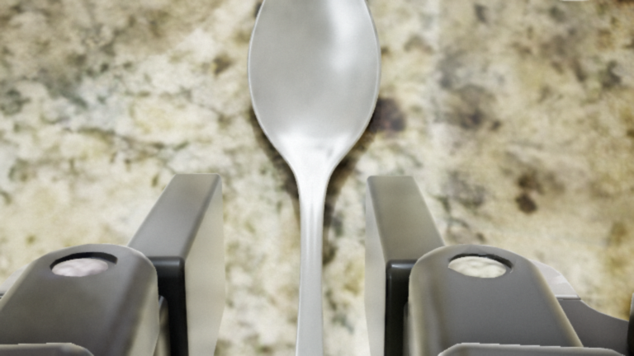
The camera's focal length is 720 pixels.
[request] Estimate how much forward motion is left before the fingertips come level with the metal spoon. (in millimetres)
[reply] About 79 millimetres
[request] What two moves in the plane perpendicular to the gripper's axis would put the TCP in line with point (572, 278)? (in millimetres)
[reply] Right: 64 millimetres and down: 30 millimetres
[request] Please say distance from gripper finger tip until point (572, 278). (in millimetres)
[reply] About 89 millimetres
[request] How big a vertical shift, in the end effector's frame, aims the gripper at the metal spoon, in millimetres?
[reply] Up: 13 millimetres
